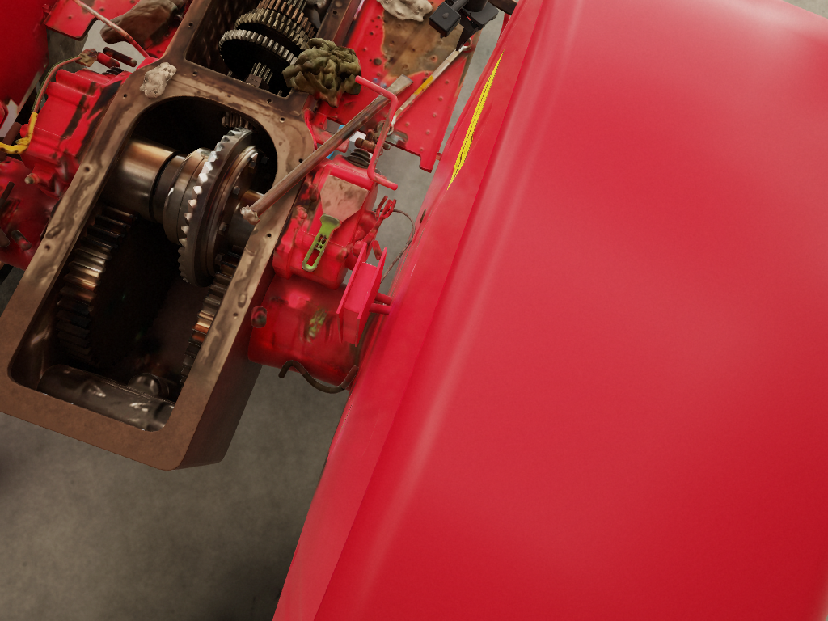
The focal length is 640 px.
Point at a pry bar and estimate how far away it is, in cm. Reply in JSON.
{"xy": [284, 187], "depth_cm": 113.2}
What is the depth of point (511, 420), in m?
0.468
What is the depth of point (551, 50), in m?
0.547
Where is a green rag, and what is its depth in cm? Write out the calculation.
Pixel: (310, 71)
Edge pixels: (314, 98), (336, 45)
Size in the image = √((336 − 314)² + (98 − 45)²) = 57 px
Actual size ≈ 11.0 cm
Distance from the camera = focal length × actual size ÷ size in the image = 640 × 11.0 ÷ 57 = 123.5 cm
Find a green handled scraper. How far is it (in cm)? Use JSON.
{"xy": [344, 206], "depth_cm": 116.7}
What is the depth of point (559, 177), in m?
0.504
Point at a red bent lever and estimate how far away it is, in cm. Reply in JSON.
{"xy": [382, 91], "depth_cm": 117.4}
